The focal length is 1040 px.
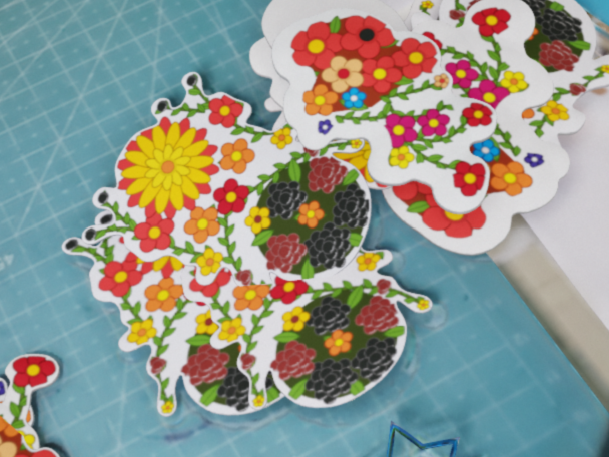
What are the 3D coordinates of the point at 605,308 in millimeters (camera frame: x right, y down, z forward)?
(63, 17, 226)

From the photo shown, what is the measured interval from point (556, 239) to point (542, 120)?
28 millimetres

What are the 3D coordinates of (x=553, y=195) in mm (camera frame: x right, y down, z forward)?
(55, -7, 235)

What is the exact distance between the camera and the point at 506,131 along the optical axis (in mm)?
242

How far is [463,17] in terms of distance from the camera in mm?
257

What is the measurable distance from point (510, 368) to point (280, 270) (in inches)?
2.06

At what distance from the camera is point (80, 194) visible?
0.245 m

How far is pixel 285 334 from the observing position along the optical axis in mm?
219

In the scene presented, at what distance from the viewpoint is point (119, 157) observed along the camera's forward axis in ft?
0.799

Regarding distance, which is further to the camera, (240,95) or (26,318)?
(240,95)

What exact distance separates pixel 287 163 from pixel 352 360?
0.167 feet

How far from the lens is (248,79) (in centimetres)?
26.2

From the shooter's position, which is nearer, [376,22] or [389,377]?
[389,377]

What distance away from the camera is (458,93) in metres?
0.247

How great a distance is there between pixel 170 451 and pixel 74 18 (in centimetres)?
12.5

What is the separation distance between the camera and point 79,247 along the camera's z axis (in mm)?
234

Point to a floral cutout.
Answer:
(213, 170)
